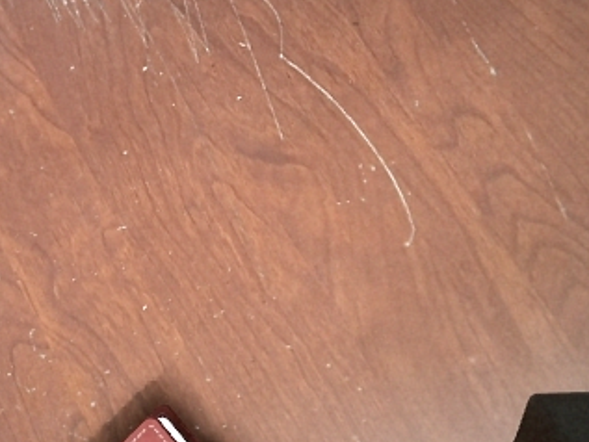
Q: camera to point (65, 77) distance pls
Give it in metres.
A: about 0.309 metres
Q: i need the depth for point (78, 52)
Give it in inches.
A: about 12.1 inches
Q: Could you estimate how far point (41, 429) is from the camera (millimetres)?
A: about 310 millimetres
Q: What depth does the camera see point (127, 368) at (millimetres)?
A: about 306 millimetres
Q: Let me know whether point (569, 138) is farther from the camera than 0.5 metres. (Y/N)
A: N
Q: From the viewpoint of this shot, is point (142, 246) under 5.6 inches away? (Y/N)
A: N
